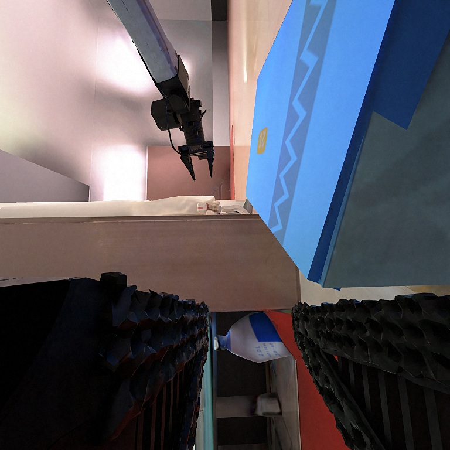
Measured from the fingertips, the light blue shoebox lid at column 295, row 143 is 14.0 centimetres away.
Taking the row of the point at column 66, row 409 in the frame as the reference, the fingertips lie above it.
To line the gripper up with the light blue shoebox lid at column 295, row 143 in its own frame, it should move 4.8 centimetres to the right and 12.4 centimetres up.
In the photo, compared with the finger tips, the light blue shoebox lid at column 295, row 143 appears higher.
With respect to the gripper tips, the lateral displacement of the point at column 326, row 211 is 4.7 centimetres to the right.
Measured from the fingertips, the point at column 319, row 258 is 6.3 centimetres away.
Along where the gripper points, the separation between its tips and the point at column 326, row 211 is 1.1 centimetres.
